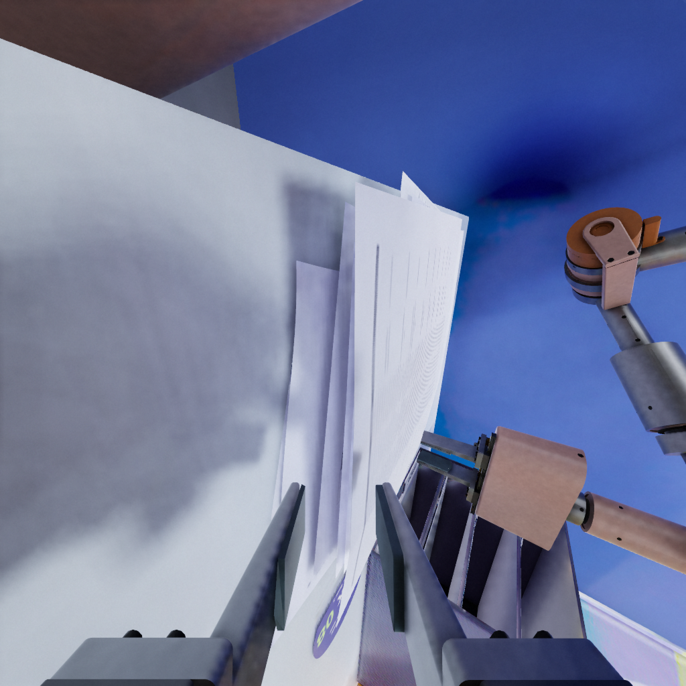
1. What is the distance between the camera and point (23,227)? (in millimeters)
Looks like 63 millimeters.
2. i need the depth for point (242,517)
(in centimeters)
It's roughly 14.7 centimeters from the lens.
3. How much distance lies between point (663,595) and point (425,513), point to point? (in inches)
It comes to 21.0 inches.
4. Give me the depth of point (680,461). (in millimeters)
Maybe 503 millimeters.
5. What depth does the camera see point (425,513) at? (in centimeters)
Depth: 64.5 centimeters.
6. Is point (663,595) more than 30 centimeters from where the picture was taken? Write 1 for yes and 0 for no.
1
